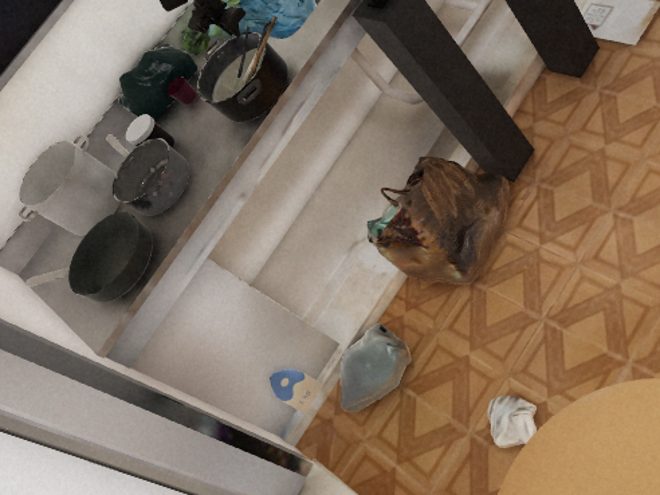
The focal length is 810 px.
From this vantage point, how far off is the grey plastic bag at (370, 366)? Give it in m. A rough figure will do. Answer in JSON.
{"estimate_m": 2.6}
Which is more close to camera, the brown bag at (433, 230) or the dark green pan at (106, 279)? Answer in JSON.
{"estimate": "dark green pan"}
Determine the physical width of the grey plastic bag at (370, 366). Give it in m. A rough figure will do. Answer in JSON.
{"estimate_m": 0.3}
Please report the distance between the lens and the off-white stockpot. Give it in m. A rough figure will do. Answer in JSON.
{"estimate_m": 2.2}
